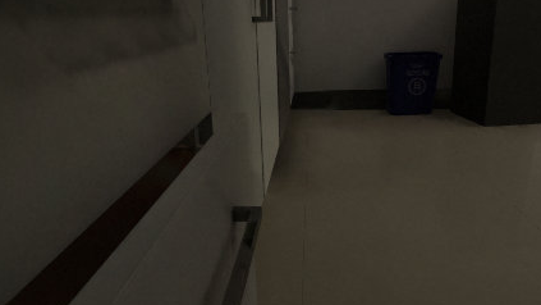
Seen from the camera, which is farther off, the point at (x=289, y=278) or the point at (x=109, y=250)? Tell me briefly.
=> The point at (x=289, y=278) sits farther back.
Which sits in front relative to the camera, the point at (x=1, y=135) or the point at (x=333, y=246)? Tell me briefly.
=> The point at (x=1, y=135) is the nearer one.
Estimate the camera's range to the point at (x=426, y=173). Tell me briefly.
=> About 147.1 centimetres.
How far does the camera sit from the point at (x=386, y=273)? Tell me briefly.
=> Roughly 91.6 centimetres from the viewpoint.
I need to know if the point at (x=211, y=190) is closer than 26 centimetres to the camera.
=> No.
